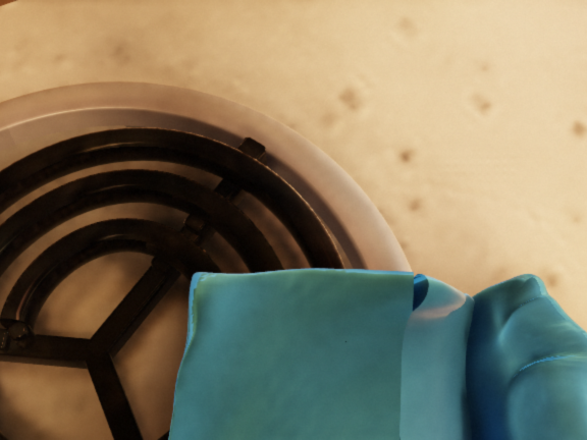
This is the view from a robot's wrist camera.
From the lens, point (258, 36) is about 23 cm away.
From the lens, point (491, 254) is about 20 cm away.
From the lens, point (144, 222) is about 18 cm away.
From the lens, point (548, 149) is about 21 cm away.
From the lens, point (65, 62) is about 23 cm away.
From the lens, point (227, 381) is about 14 cm away.
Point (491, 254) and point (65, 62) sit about 11 cm from each other.
